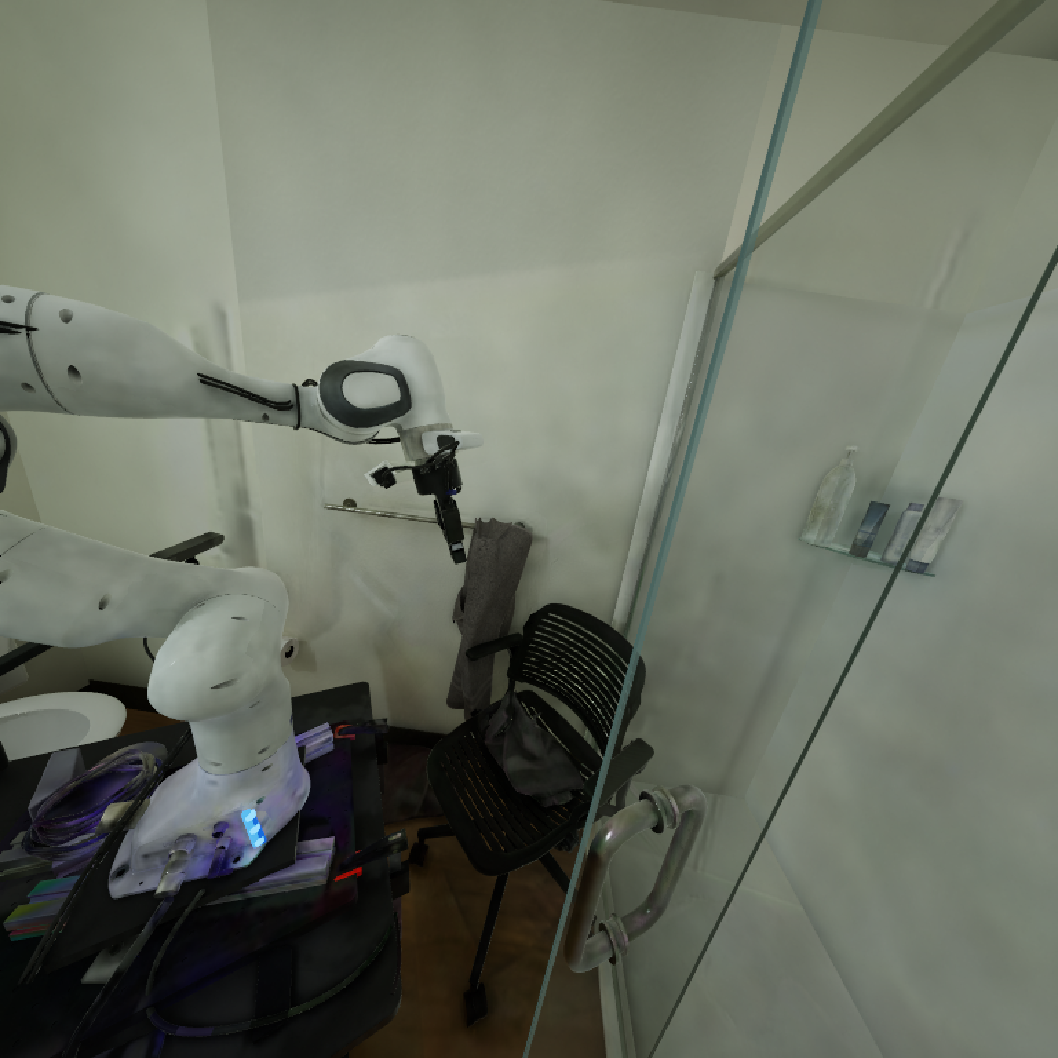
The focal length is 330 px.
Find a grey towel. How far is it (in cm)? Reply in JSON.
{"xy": [486, 615], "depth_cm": 111.5}
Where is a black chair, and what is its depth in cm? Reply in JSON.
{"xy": [509, 861], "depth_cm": 75.7}
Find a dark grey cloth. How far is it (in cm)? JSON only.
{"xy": [524, 740], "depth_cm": 105.5}
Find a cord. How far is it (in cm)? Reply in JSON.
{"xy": [154, 1015], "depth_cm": 37.5}
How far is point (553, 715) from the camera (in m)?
1.18
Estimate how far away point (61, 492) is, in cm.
121.3
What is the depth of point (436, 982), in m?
0.89
